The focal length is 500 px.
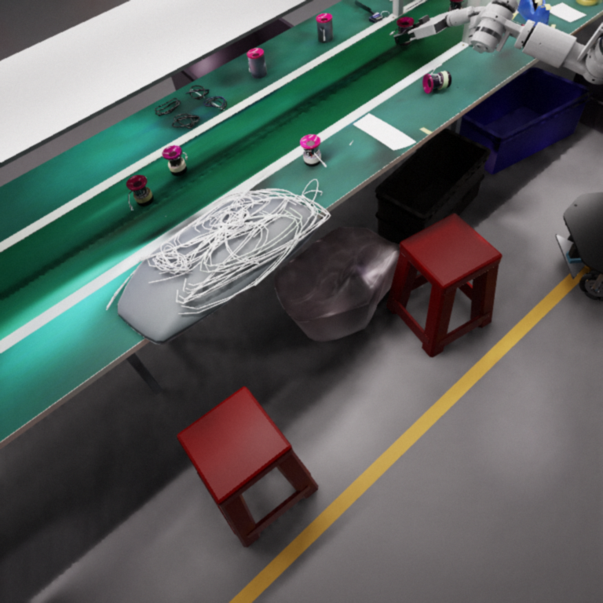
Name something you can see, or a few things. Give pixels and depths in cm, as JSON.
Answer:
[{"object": "long white sheet", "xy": [384, 136], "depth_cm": 195.2}, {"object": "white paper sheet", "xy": [561, 10], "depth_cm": 233.3}, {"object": "dark glossy sack", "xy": [352, 266], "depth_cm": 213.2}, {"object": "red stool", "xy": [224, 467], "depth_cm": 156.0}]

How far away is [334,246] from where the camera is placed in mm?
2215

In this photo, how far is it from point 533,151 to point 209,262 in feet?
7.182

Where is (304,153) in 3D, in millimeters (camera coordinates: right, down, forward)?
(10, -559, 1884)

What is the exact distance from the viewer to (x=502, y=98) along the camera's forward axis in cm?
295.9

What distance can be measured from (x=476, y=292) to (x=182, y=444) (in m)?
1.317

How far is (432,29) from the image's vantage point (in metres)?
2.026

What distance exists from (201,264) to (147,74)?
54.8cm

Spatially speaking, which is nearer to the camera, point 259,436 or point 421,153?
point 259,436

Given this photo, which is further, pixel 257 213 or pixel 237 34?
pixel 257 213

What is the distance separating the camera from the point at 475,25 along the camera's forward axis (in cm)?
184.4

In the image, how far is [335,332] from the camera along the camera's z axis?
2232mm

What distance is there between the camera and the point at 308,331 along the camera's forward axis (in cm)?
220.7

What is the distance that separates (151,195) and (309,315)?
0.780 m

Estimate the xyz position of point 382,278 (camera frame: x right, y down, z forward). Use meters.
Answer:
(0.347, -0.099, 2.133)

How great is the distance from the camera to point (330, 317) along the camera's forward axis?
6.819 feet

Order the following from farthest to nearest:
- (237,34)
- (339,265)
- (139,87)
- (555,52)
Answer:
1. (339,265)
2. (555,52)
3. (237,34)
4. (139,87)

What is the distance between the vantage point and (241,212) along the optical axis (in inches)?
65.76
